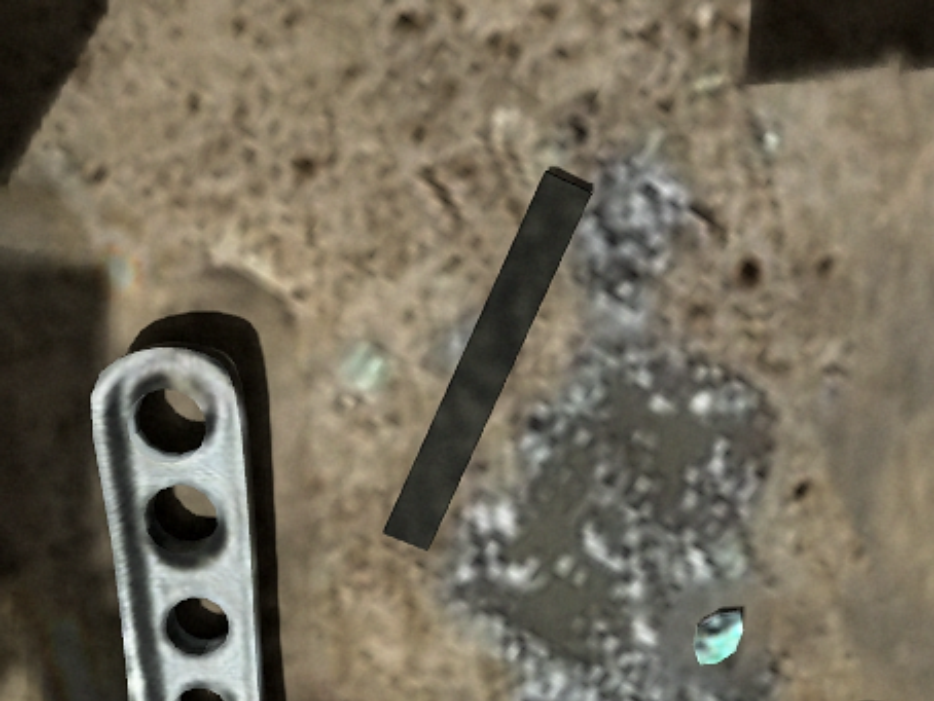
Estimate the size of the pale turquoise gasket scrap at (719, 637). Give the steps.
Real size: about 1.1 cm
Opposite edges: (693, 637), (740, 637)
Size in pixels = 740 - 693 = 47 px
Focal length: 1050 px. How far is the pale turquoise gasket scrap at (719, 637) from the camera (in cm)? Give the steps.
Depth = focal length * real size / size in pixels = 1050 * 1.1 / 47 = 24.6 cm
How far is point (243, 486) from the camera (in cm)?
21.8
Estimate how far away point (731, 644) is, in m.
0.240
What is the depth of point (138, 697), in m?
0.225
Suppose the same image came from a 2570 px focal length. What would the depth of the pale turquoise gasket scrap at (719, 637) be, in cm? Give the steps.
Depth = focal length * real size / size in pixels = 2570 * 1.1 / 47 = 60.1 cm
